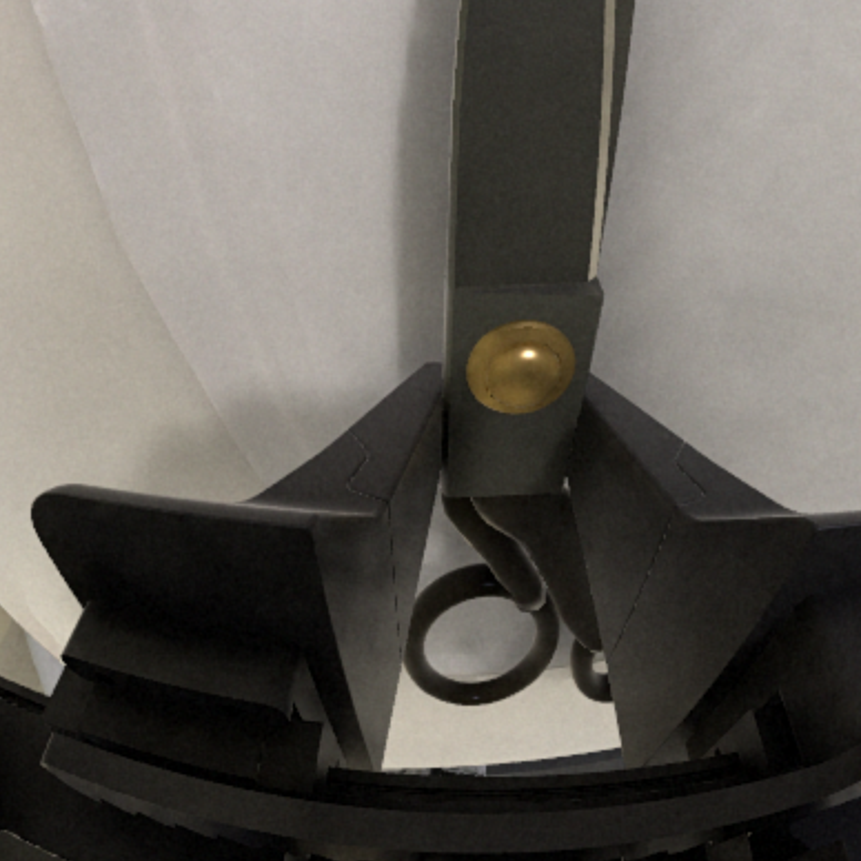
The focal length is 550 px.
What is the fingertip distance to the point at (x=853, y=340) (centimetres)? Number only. 9
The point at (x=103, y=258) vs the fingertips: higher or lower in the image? higher
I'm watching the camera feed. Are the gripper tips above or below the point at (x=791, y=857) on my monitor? above
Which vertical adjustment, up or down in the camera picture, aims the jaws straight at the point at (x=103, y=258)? up
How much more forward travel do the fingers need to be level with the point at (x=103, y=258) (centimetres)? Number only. 1
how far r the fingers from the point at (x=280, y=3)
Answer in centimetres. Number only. 9
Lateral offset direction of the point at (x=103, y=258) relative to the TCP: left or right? left
